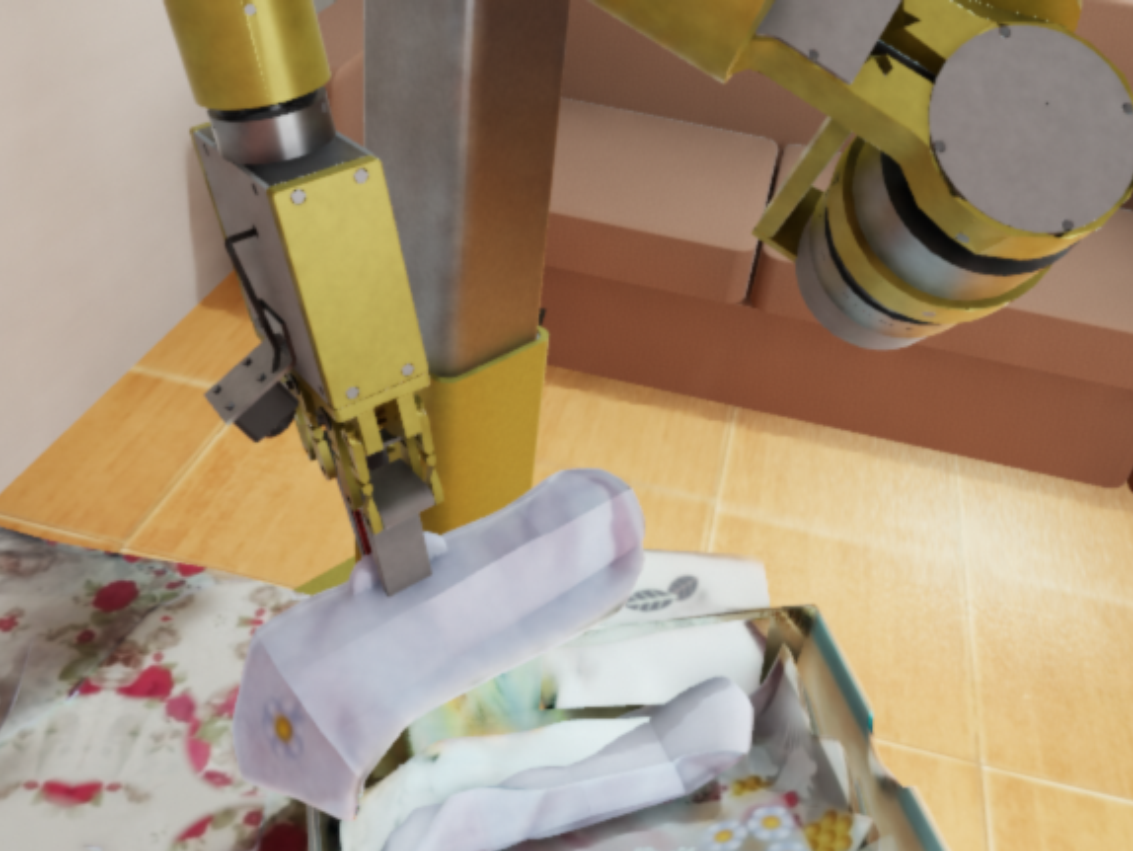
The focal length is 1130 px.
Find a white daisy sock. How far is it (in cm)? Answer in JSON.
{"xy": [397, 668], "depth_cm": 50.3}
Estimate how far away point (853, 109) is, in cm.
35.5
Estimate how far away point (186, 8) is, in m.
0.36
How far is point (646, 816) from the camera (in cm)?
72.2
